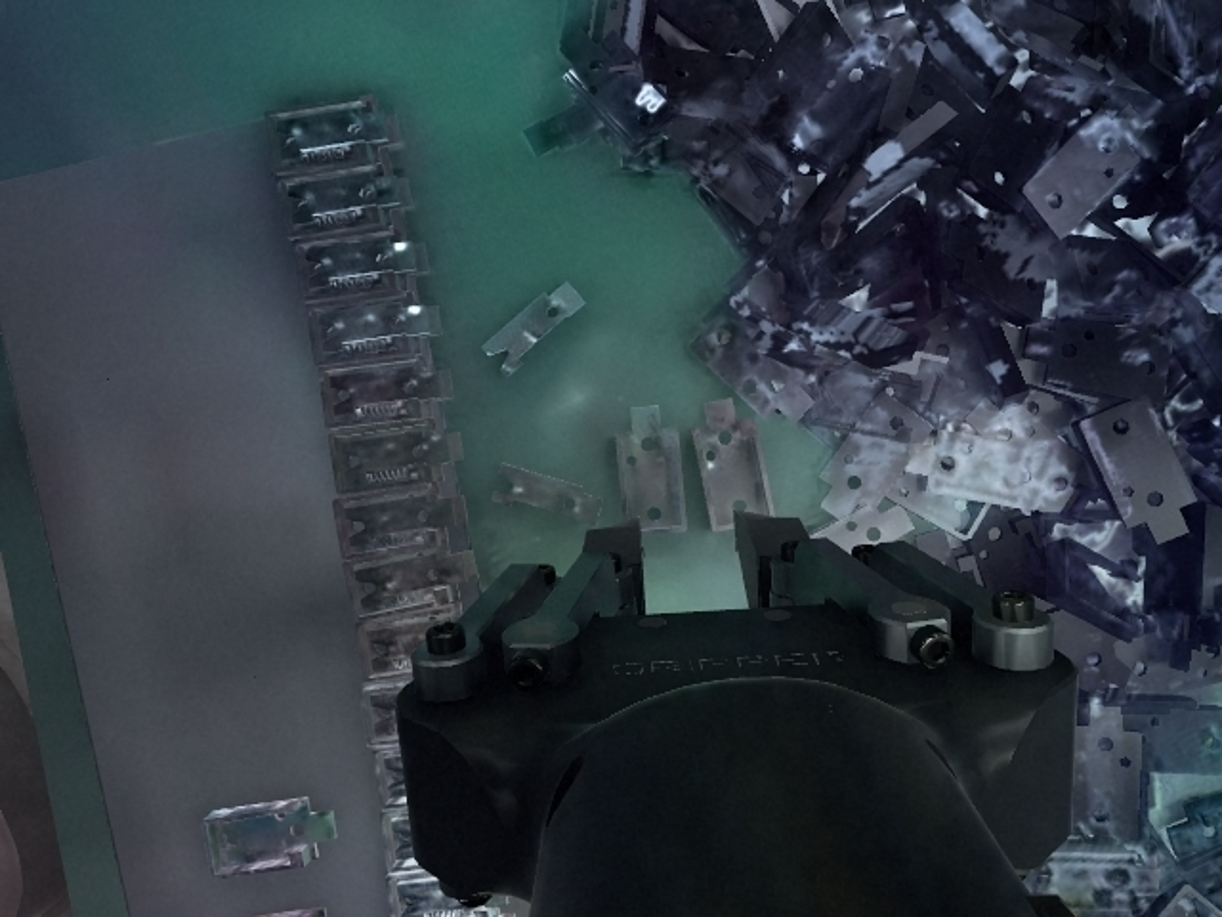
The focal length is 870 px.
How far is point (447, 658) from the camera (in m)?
0.117
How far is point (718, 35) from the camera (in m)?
0.252
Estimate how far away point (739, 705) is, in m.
0.086
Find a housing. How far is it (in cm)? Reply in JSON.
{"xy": [388, 451], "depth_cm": 25.6}
